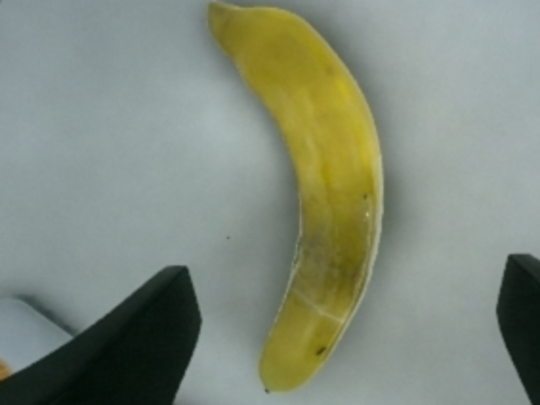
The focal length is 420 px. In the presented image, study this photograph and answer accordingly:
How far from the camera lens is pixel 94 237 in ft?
0.83

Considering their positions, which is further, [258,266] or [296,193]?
[258,266]

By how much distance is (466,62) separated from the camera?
14.8cm

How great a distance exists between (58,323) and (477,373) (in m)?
0.26

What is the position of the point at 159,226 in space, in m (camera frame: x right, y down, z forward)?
(-0.053, 0.014, 0.233)

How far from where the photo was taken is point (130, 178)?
0.744ft

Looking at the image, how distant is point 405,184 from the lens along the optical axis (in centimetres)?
17.3

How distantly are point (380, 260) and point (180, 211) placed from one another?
0.335ft

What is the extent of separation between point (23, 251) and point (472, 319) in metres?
0.26

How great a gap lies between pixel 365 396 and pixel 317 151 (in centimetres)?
15.6

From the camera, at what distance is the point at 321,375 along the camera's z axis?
23.3 cm

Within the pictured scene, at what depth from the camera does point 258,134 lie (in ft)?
0.63

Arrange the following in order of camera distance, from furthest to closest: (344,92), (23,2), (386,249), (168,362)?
(23,2)
(386,249)
(344,92)
(168,362)

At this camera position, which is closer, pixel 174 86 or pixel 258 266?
pixel 174 86

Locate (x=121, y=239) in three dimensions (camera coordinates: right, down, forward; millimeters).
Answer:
(-76, 22, 246)

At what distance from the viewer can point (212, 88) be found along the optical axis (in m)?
0.19

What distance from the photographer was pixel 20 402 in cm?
7.2
